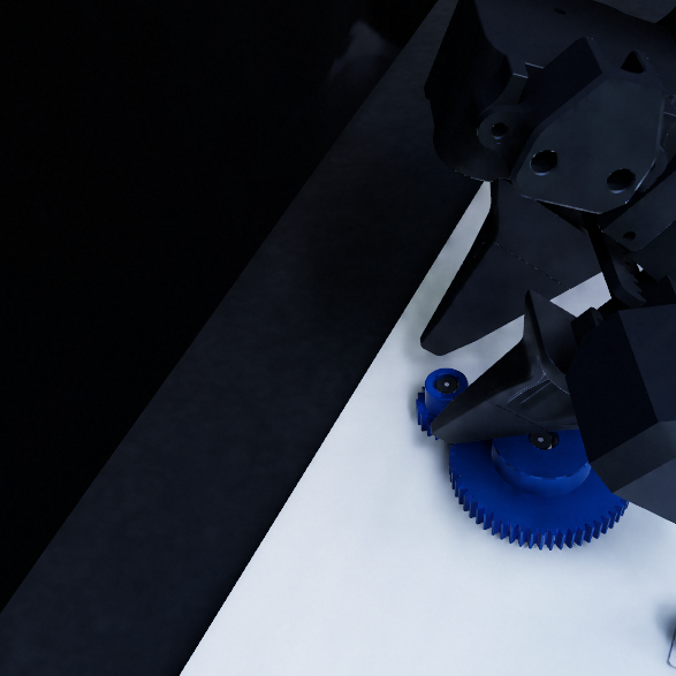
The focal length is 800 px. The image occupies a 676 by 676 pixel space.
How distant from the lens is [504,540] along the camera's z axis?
0.884 ft

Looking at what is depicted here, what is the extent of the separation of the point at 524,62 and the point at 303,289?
20.7cm

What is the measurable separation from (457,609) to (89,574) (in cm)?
13.1

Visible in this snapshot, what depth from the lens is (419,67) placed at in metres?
0.504

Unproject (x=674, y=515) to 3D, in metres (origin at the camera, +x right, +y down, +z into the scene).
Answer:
(0.076, 0.040, 0.185)

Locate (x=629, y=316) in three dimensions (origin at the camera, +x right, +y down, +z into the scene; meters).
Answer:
(0.068, -0.005, 0.191)

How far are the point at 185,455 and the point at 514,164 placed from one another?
0.189m

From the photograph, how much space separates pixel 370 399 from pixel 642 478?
15.3 centimetres

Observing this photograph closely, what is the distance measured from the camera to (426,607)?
25.6 centimetres

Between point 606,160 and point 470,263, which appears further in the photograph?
point 470,263

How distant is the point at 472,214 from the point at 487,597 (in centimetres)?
19.5

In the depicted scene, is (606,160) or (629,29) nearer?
(606,160)

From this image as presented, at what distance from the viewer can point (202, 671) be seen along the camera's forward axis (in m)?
0.247

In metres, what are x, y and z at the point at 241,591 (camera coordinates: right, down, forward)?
(-0.032, 0.085, 0.265)

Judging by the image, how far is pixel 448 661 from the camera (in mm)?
243

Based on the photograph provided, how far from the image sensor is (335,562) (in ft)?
0.884

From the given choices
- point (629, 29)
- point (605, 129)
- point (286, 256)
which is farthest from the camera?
point (286, 256)

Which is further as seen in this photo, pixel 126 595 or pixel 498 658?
pixel 126 595

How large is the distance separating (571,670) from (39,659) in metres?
0.172

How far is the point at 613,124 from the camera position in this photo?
0.560 ft

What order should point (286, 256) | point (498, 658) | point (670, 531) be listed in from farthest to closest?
point (286, 256), point (670, 531), point (498, 658)

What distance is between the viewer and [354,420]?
12.23 inches

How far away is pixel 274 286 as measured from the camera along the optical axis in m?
0.379
